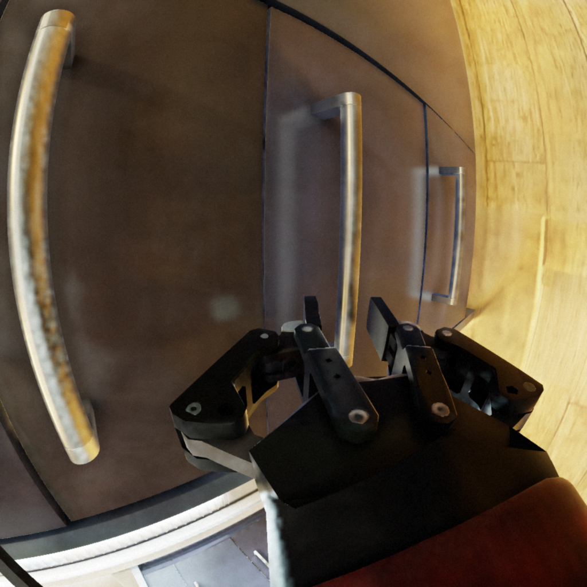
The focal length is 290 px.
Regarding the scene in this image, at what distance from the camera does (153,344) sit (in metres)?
0.129

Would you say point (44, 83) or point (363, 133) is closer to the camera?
point (44, 83)

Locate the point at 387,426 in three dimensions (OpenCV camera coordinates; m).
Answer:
(0.027, 0.039, 0.075)

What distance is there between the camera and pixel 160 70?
100mm

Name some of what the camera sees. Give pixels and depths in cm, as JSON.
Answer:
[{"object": "drawer", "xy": [443, 163], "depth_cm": 31.5}]

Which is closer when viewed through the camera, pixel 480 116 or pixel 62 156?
pixel 62 156

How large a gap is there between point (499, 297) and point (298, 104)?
580 mm

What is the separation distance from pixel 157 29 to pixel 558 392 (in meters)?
0.791

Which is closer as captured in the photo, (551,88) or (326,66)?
(326,66)

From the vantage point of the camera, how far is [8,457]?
76 millimetres

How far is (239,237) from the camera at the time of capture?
0.499ft

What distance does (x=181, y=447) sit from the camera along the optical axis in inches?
5.81

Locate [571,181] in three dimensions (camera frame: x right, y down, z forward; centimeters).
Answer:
(54.0, -21.7, 34.9)

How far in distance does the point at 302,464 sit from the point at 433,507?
0.039 meters

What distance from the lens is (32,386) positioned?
8.8cm

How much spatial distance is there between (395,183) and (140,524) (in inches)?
13.28

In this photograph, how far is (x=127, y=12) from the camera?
0.077 metres

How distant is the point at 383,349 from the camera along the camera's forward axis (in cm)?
14.0
